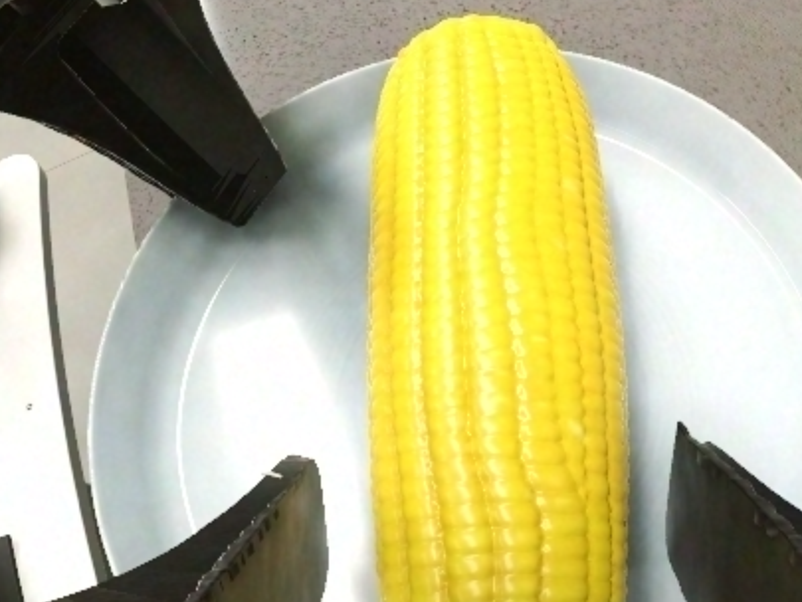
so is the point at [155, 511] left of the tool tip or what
Yes.
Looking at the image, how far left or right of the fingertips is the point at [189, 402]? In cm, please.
From here, 6.9cm to the left.
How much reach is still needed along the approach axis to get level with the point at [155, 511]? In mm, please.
That'd be 12mm.
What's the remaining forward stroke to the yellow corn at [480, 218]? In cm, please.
That'd be 1.0cm.
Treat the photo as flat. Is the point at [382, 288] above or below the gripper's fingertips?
In the photo, the point at [382, 288] is above the gripper's fingertips.
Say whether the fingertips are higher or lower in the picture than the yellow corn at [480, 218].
In the picture, the fingertips appear lower than the yellow corn at [480, 218].
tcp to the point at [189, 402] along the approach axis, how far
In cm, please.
Something like 3.2cm.
